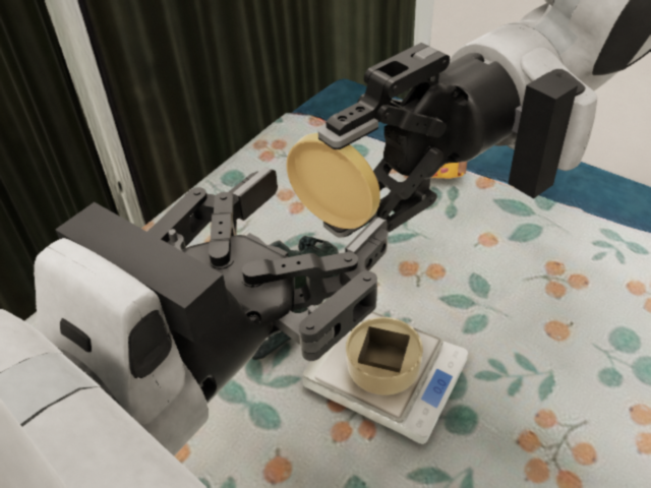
The round tub located at (368, 357) and point (299, 337): which one is nearer to the camera?
It looks like point (299, 337) is nearer.
Point (323, 271) and point (305, 382): which one is nearer to the camera?
It looks like point (323, 271) is nearer.
camera to point (295, 160) distance pls
Roughly 19.9 inches.
Determine the distance from point (507, 139) to the round tub located at (368, 357).
Roughly 9.0 inches.
